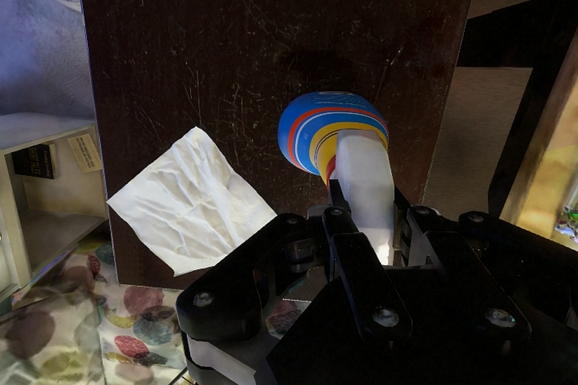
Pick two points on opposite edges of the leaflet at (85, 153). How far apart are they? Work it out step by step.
Actual size ~ 14.7 cm
Endpoints: (78, 136), (93, 170)
Size in pixels = sqrt((93 - 78)**2 + (170 - 136)**2) = 37 px
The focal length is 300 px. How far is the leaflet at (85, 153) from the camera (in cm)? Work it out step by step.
Depth = focal length * actual size / size in pixels = 300 * 14.7 / 37 = 119.2 cm
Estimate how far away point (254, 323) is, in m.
0.078
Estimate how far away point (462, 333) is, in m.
0.071
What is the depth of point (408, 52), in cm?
38.2
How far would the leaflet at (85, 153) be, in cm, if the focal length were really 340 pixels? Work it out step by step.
Depth = focal length * actual size / size in pixels = 340 * 14.7 / 37 = 135.1 cm
